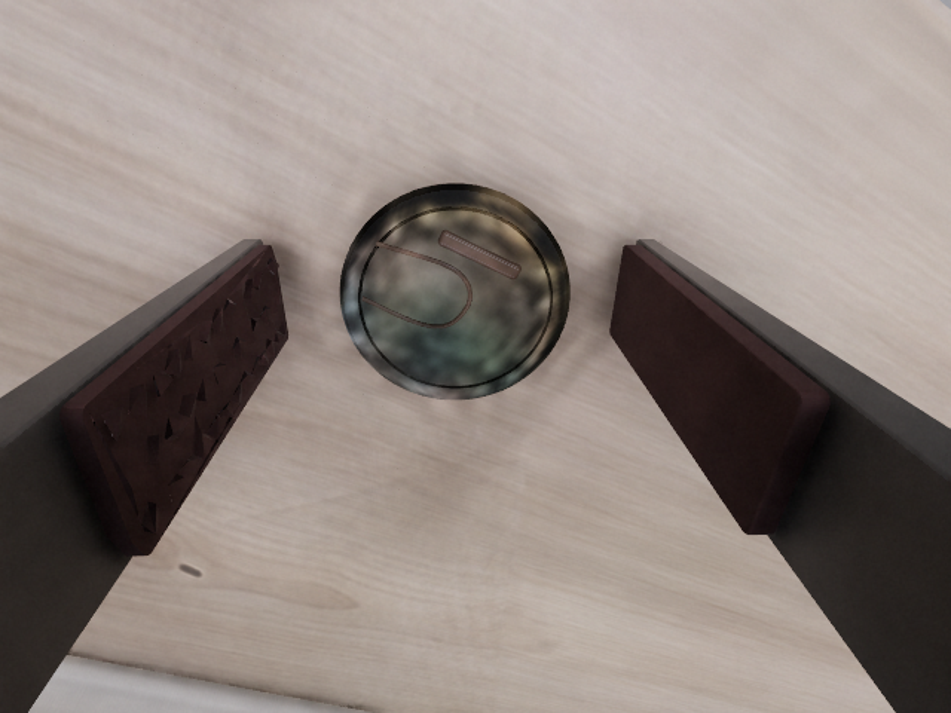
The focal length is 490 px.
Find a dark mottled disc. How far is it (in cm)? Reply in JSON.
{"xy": [468, 331], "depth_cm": 10.5}
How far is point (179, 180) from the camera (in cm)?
9.1
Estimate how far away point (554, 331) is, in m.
0.107
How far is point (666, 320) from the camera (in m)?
0.076
